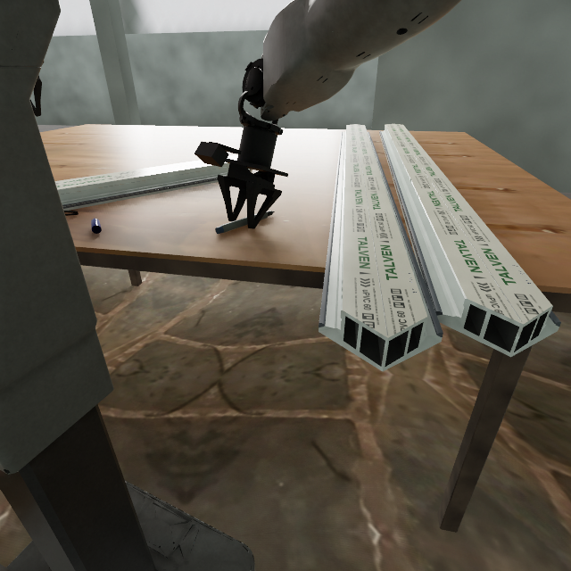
What's the camera's distance to the long white profile at column 456, row 254?
Options: 142.5 cm | 25.6 cm | 45.3 cm | 80.4 cm
=> 45.3 cm
what depth is point column 39, row 414 at
Options: 44.9 cm | 26.3 cm
=> 44.9 cm
I want to know how far the long white profile at column 456, row 254 is from point column 414, row 144.
Options: 119.3 cm | 170.8 cm | 83.4 cm
=> 83.4 cm
Is point column 414, row 144 more than 80 cm from where the picture was taken?
Options: Yes | No
=> Yes
What's the camera's distance to point column 343, row 10?
Options: 22.6 cm | 37.5 cm
=> 37.5 cm
Find the depth of point column 57, row 320.
Options: 30.5 cm | 21.4 cm | 43.4 cm | 15.0 cm
=> 43.4 cm
